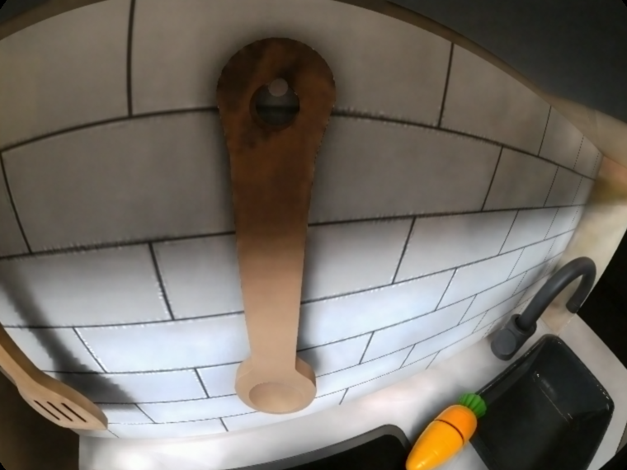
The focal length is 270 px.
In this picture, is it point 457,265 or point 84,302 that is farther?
point 457,265

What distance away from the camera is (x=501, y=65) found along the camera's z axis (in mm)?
73

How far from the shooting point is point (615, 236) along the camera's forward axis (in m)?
0.180

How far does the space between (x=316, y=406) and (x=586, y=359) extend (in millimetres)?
407

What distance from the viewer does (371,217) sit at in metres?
0.097

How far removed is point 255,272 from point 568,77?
0.348 ft

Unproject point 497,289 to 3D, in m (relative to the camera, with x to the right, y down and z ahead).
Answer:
(0.161, 0.047, 0.193)

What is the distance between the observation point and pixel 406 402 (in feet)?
0.668

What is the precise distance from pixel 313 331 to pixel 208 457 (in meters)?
0.152

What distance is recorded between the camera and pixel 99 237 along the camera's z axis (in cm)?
6.4

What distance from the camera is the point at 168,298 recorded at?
8.5 centimetres

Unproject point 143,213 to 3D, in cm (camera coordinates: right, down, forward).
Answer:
(-4.9, -0.6, 6.7)

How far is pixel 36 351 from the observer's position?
71 millimetres

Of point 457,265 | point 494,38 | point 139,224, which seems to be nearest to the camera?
point 494,38

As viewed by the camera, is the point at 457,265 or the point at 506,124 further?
the point at 457,265

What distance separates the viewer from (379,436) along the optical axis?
0.173m

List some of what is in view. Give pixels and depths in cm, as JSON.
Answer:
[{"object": "carrot", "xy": [435, 440], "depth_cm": 14.4}, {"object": "wooden slotted spatula", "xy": [75, 415], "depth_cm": 7.1}, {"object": "tap spout", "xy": [587, 274], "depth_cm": 18.4}, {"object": "wooden spoon", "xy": [268, 234], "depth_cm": 5.9}]

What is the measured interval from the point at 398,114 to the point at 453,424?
0.216 metres
